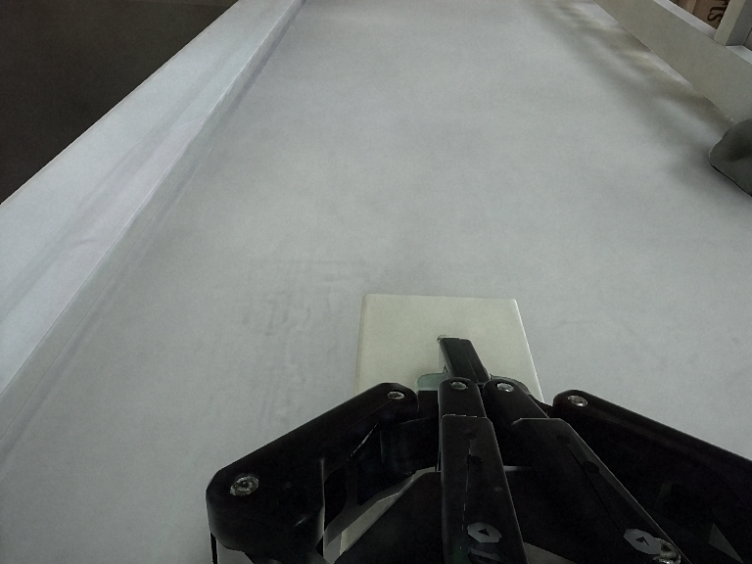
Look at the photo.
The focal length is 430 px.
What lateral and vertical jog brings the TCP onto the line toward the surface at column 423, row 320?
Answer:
0.7 cm left / 0.8 cm up
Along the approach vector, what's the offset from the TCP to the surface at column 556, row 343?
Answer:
about 3.5 cm
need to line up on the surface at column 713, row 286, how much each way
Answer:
15.7 cm right / 1.5 cm up
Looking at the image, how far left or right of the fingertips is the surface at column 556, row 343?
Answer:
5.6 cm right
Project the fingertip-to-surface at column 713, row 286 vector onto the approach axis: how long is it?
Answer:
about 7.5 cm
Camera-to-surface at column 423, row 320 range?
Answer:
about 20.6 cm
